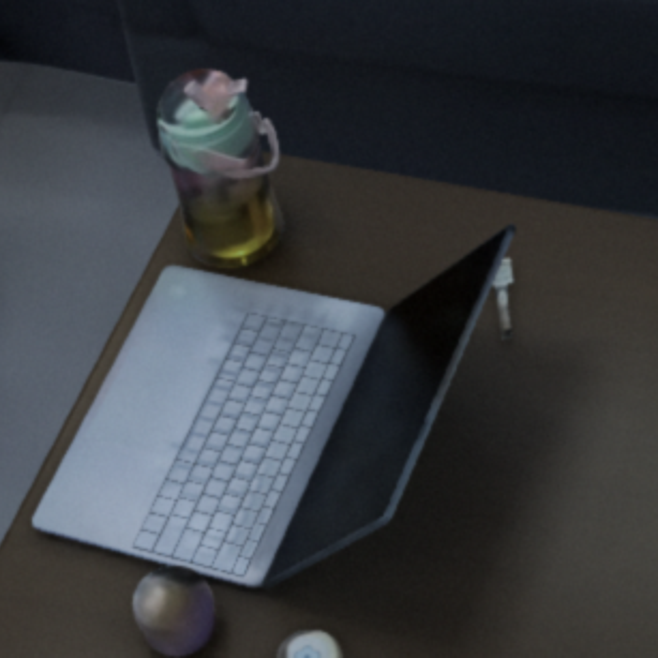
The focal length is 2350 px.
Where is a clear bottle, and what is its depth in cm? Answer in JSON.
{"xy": [217, 183], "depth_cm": 224.9}
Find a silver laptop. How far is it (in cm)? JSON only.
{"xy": [245, 440], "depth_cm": 217.8}
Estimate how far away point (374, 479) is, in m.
1.971
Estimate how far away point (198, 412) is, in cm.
221.3
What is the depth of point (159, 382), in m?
2.248
